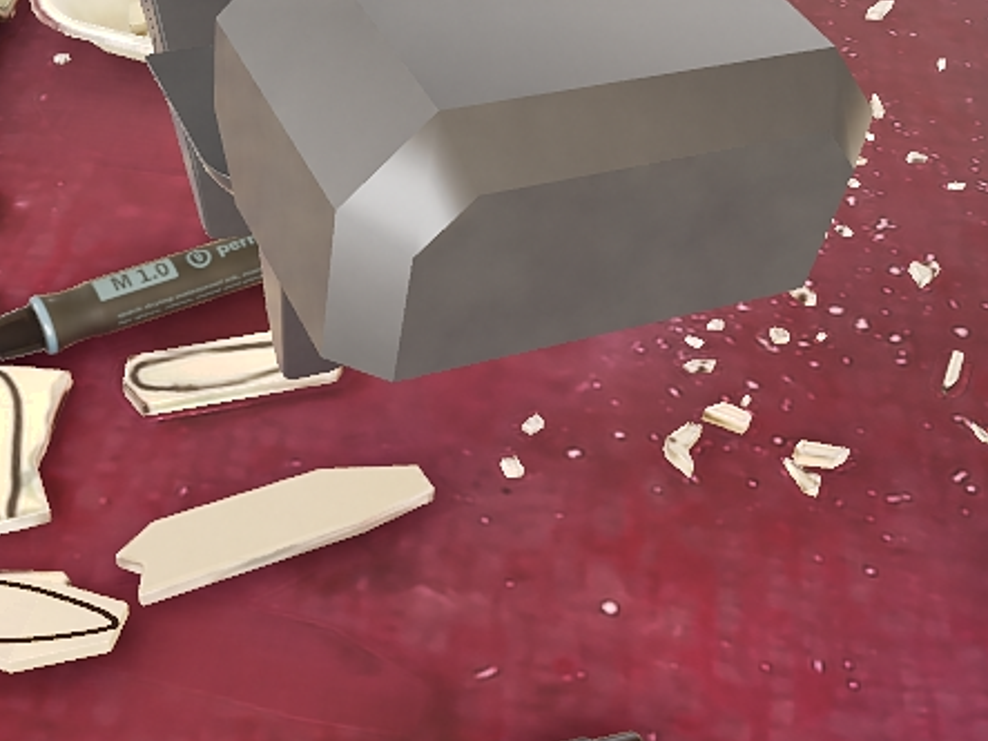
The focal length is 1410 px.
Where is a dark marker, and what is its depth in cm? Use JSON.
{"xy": [59, 331], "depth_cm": 36.5}
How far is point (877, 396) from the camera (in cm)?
37.3
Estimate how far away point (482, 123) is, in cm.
12.6
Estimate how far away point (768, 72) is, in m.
0.136
